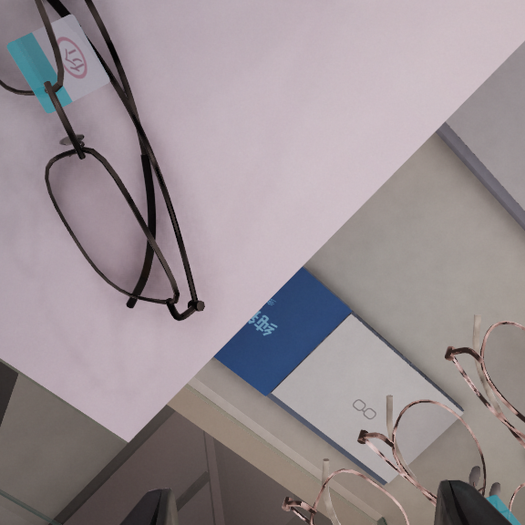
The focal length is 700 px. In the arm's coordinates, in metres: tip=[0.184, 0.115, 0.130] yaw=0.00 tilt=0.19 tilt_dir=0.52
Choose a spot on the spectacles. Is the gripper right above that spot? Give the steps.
Spectacles: pixel (77, 183)
Going straight down, the gripper lands at: (215, 216)
Offset right in the image ≈ -0.038 m
Offset up in the image ≈ 0.018 m
Image right, in the arm's axes = (cos(yaw), sin(yaw)) = (cos(0.00), sin(0.00)) = (1.000, 0.000)
Image up, in the arm's axes = (-sin(yaw), cos(yaw)) = (0.000, 1.000)
Move = offset right · image right + offset up · image up = -0.038 · (1.000, 0.000) + 0.018 · (0.000, 1.000) = (-0.038, 0.018) m
Target = tip + move = (0.184, 0.115) + (-0.038, 0.018) = (0.146, 0.133) m
Length of the move = √((-0.038)² + 0.018²) = 0.042 m
Lined up (within 0.02 m)? 0.042 ≥ 0.02, so no
